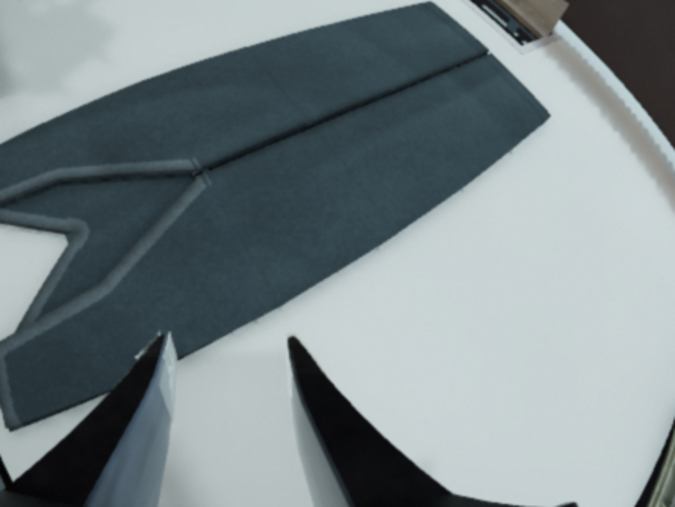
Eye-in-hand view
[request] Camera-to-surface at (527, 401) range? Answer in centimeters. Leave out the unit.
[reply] 22.1
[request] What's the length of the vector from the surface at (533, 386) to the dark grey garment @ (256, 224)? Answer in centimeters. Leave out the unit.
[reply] 19.3
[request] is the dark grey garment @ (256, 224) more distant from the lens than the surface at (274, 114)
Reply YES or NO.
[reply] NO.
